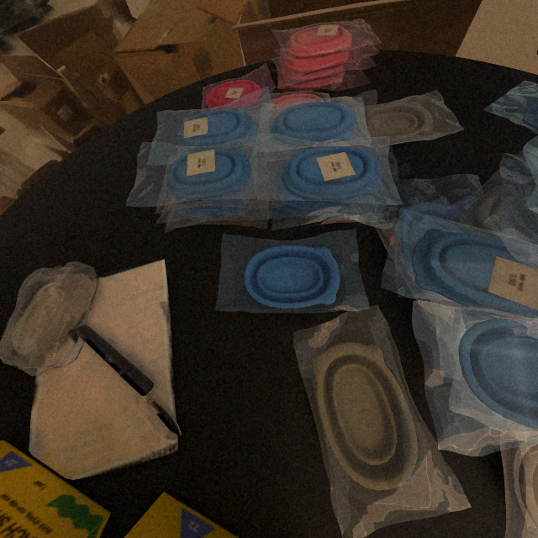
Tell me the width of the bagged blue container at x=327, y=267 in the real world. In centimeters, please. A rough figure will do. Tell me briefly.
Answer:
Looks like 11cm.
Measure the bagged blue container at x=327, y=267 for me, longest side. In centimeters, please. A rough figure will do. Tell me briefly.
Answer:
About 21cm.
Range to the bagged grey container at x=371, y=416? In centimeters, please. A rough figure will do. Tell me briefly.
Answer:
Roughly 21cm from the viewpoint.
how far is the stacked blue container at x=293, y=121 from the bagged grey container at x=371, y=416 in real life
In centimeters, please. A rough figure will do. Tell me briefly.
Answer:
Straight line: 43cm.
